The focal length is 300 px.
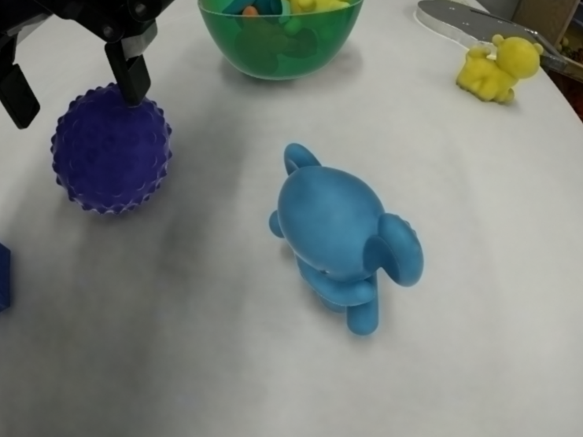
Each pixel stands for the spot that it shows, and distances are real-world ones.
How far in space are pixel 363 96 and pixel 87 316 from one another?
0.28 meters

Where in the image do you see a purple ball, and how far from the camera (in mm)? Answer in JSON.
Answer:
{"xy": [96, 126], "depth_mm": 138}

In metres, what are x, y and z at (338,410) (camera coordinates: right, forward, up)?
(0.021, 0.133, -0.099)

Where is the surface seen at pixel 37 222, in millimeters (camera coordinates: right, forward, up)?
(-223, 202, -3)

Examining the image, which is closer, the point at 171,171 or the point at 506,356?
the point at 506,356

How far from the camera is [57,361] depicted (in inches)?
5.72

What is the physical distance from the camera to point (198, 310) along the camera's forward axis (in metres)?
0.16

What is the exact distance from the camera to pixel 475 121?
0.24 metres

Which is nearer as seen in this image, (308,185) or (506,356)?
(308,185)

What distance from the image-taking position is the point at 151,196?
20.8 centimetres

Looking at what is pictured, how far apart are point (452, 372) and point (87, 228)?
0.856 feet

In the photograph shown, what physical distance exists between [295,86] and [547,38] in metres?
0.92

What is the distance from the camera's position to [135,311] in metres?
0.16

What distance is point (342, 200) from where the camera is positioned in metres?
0.09

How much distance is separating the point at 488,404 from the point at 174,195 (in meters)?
0.24

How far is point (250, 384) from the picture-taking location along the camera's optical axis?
142mm

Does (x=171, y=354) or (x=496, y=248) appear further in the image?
(x=496, y=248)

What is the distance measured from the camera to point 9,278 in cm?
17.3
